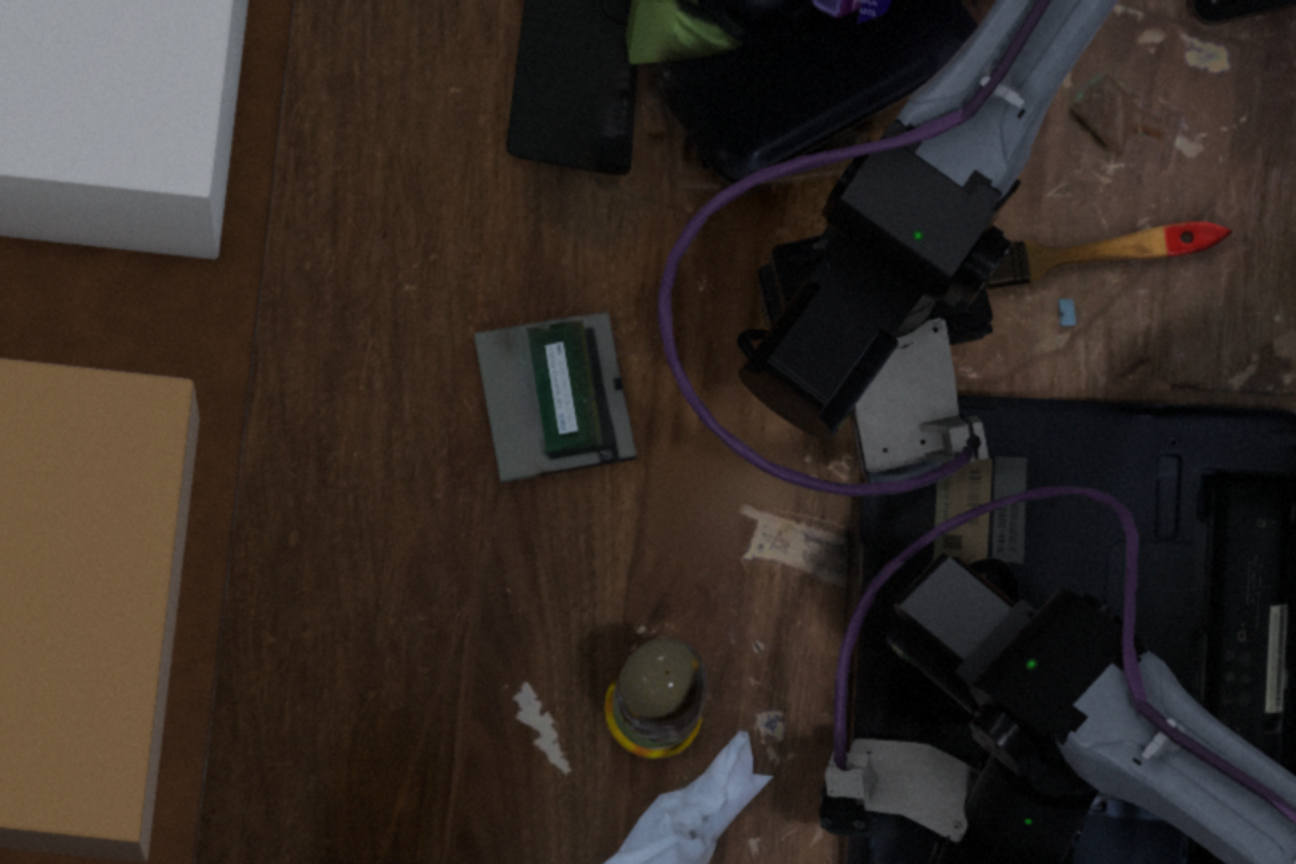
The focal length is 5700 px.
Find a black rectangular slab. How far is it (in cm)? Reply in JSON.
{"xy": [561, 82], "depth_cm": 307.1}
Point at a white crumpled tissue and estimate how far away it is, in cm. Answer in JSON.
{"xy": [657, 834], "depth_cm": 300.6}
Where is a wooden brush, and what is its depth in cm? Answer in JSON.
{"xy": [1038, 257], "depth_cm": 306.0}
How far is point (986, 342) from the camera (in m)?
3.06
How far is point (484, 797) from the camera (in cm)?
301.3
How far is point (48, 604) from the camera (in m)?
2.41
